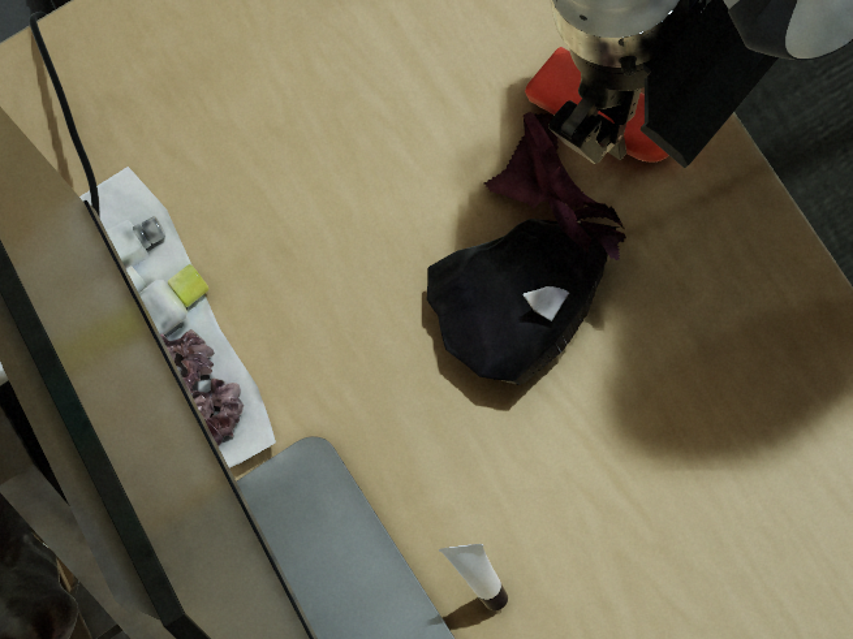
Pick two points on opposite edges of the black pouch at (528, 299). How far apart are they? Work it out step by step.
Real size ~ 11.8 cm
Edges: (443, 338), (603, 266)
Size in the image = sqrt((603 - 443)**2 + (338 - 266)**2) = 175 px
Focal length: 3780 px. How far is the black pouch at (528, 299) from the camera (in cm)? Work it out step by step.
Depth = focal length * real size / size in the image = 3780 * 11.8 / 175 = 254.9 cm
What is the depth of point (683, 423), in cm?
248.5
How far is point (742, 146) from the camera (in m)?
2.57
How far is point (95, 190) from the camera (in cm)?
266.0
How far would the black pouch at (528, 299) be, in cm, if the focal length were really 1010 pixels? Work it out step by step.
Depth = focal length * real size / size in the image = 1010 * 11.8 / 175 = 68.1 cm
